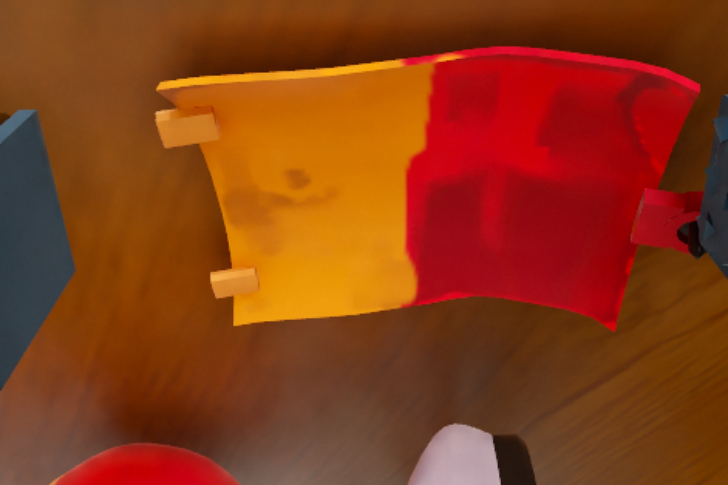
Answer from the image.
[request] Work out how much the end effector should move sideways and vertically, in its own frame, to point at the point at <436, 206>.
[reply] Right by 0.8 centimetres; down by 1.3 centimetres.
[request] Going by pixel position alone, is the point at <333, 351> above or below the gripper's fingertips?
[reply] Below.
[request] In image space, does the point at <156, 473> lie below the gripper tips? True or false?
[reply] True.
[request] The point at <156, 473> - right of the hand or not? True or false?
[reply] False.
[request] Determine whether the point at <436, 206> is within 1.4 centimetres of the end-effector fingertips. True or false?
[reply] False.
